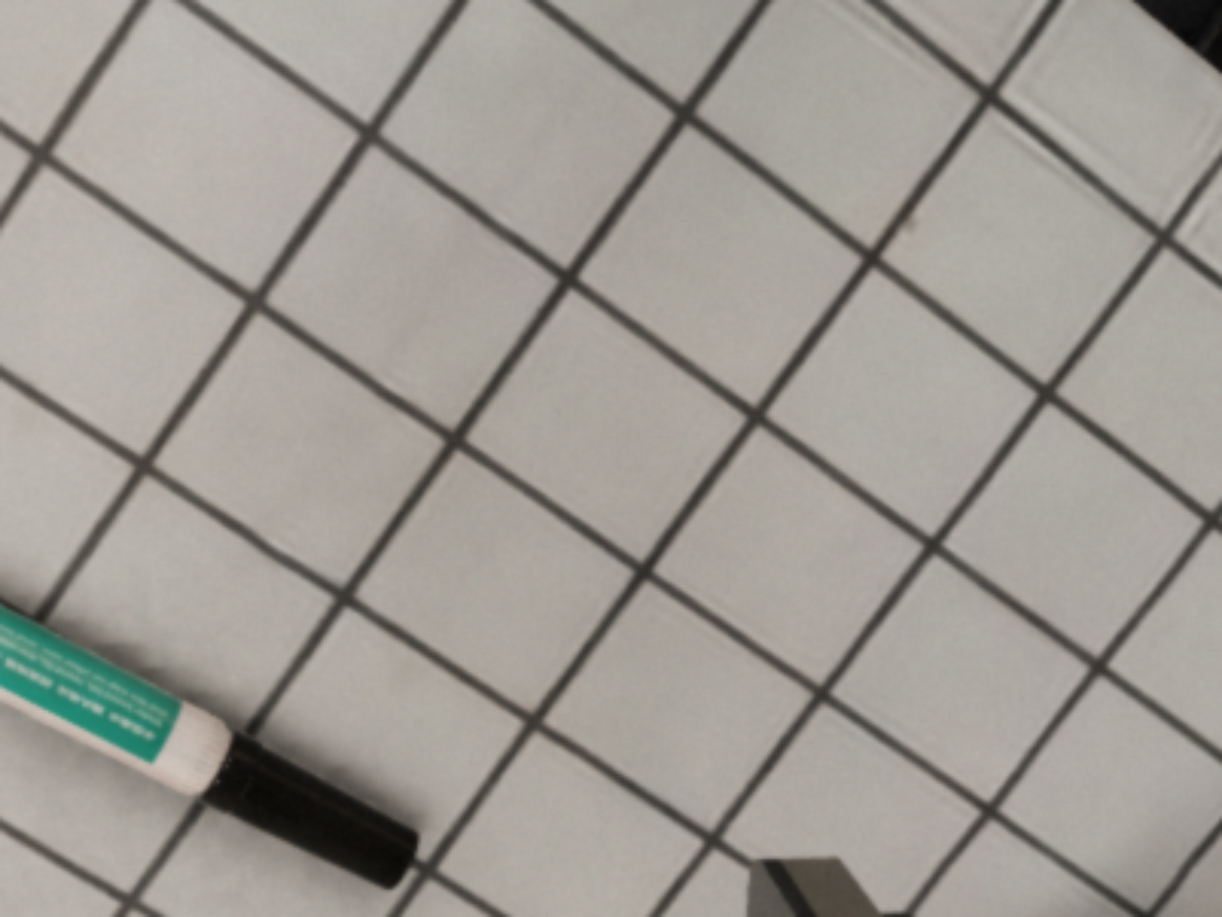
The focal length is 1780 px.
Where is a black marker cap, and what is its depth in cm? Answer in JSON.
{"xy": [251, 778], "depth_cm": 34.7}
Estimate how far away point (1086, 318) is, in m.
0.362
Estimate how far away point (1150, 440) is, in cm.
36.9
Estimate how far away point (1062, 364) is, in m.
0.363
